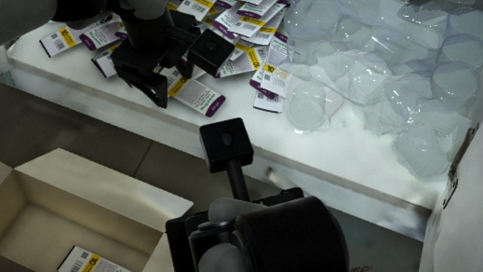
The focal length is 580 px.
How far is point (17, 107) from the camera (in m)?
0.962
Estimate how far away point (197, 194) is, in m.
0.868
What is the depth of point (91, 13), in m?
0.580
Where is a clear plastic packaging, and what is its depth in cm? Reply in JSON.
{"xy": [437, 128], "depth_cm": 69.6}
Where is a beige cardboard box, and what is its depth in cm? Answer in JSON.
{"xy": [75, 193], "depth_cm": 76.4}
